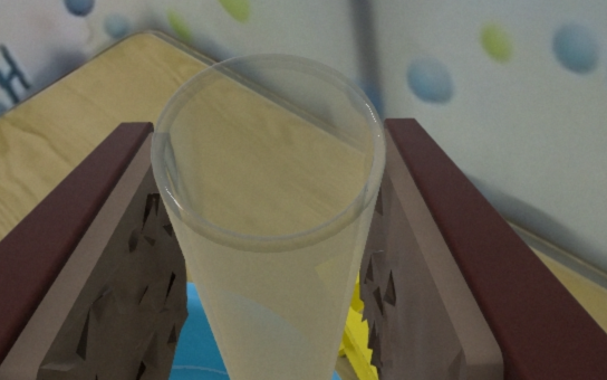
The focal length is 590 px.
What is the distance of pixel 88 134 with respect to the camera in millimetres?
585

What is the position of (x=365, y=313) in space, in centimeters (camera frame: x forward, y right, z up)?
(6.6, 0.7, -1.4)

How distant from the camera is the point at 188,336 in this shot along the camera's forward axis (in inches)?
13.98

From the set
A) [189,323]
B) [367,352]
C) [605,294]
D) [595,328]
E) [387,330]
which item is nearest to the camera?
[595,328]

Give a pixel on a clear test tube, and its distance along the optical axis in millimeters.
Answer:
[276,177], 71 millimeters

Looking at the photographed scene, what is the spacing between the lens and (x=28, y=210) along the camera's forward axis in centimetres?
53.0

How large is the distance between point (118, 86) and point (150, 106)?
2.26 inches

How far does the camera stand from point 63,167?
1.838 feet

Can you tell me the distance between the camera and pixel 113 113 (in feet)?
1.968

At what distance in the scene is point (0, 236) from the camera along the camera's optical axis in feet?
1.693

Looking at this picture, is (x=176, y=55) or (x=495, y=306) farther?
(x=176, y=55)

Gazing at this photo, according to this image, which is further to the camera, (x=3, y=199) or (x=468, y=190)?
(x=3, y=199)

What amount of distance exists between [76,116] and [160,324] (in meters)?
0.598

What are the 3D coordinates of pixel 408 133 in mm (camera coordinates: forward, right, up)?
(61, 11, 6)

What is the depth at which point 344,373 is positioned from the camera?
0.380m

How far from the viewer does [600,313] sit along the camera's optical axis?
1.225 feet
